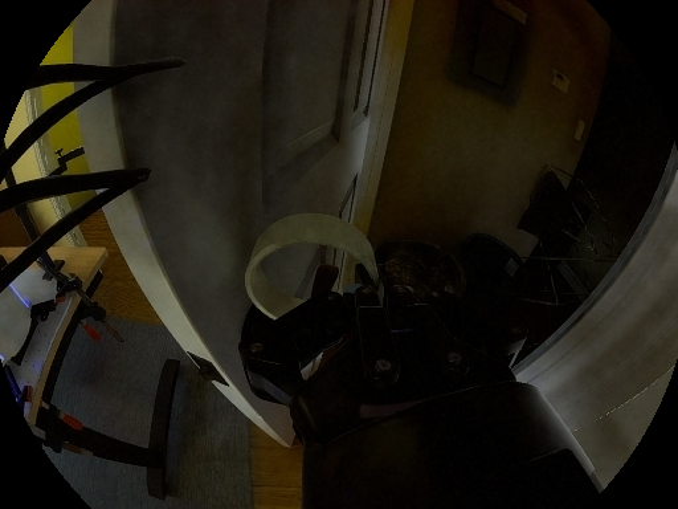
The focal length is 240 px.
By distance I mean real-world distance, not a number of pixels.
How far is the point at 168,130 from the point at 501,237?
5.369 ft

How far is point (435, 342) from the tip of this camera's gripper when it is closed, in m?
0.10

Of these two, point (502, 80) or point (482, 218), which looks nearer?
point (502, 80)

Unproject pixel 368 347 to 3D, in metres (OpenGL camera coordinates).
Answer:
(0.010, -0.032, -0.079)

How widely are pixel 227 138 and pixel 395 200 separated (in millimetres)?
1021

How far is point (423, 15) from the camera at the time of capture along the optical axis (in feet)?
1.75

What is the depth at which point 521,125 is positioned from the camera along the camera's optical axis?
32.39 inches

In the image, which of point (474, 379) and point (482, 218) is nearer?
point (474, 379)

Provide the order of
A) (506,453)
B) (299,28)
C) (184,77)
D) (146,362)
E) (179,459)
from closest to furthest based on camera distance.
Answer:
(506,453), (184,77), (299,28), (179,459), (146,362)

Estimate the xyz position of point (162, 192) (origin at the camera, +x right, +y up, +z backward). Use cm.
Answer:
(-7.3, 2.5, -8.0)

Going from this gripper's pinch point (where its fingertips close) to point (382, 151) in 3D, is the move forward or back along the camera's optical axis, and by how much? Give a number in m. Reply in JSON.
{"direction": "forward", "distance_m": 0.652}

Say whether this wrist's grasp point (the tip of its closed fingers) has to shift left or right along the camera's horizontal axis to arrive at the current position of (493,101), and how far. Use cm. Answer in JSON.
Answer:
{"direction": "right", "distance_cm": 64.3}

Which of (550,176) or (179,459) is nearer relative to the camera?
(179,459)

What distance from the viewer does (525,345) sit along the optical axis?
4.067 ft

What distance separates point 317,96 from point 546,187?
1.34 metres

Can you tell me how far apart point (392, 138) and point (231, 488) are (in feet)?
5.05

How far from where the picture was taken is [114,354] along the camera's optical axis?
2.795ft

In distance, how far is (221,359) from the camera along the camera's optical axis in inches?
6.34

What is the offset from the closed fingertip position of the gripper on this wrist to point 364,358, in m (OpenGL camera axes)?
(-0.013, -0.018, 0.098)

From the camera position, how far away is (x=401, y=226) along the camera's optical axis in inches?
45.85

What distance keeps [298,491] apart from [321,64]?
3.943 ft

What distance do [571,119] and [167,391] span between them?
245.0cm

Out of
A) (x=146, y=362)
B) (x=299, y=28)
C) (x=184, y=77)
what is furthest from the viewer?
(x=146, y=362)

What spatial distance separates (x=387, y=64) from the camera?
1.976 ft

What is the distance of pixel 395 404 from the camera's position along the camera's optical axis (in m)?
0.06

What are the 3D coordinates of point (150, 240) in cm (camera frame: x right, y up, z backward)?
(-7.8, 0.6, -8.0)

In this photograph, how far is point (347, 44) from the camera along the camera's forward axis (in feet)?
0.87
